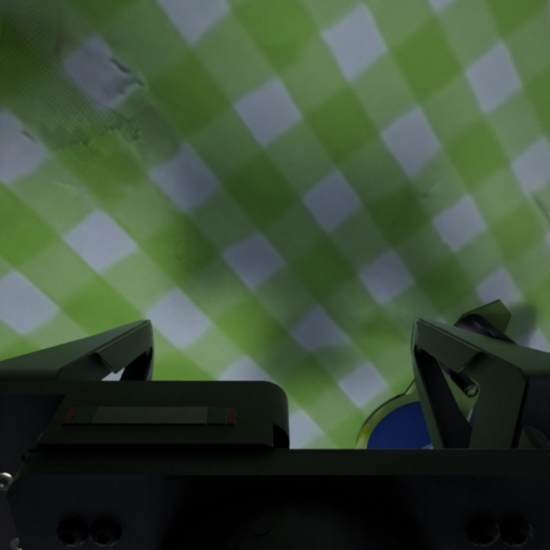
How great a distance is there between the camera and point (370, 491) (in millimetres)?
93

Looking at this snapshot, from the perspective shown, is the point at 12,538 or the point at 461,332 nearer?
the point at 12,538

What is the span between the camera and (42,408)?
0.111 metres

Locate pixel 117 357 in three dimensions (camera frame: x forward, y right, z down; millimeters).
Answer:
(148, -44, 23)

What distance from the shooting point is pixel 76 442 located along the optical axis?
3.79 inches

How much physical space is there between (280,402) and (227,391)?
1.1 cm

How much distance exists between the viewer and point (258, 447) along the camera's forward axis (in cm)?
9.6

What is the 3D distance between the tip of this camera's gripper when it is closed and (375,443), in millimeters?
216

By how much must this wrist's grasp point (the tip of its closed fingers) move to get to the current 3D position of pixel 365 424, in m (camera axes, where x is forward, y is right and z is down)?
(0.184, 0.062, 0.084)

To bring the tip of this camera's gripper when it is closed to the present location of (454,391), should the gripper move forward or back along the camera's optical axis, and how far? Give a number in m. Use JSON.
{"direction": "forward", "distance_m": 0.192}

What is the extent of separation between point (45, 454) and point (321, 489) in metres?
0.050

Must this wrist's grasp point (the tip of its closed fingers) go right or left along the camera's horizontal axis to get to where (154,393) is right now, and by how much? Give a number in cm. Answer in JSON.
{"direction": "left", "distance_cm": 2.9}

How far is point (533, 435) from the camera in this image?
0.330 ft

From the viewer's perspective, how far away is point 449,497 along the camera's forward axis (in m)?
0.093

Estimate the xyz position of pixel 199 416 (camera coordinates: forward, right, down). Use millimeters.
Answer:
(102, -15, 27)

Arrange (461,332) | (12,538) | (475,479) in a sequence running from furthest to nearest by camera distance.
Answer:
(461,332) → (12,538) → (475,479)

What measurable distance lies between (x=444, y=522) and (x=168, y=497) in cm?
5.0

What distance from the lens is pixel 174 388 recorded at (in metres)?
0.111

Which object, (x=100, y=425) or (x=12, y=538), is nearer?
(x=100, y=425)

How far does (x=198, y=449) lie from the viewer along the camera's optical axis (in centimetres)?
9.7

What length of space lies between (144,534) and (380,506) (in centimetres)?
4.3

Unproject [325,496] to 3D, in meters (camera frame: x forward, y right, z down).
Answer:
(0.093, 0.009, 0.039)

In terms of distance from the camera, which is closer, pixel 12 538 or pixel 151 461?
pixel 151 461

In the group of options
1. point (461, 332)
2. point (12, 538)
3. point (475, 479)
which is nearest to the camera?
point (475, 479)

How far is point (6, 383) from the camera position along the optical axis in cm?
11.3
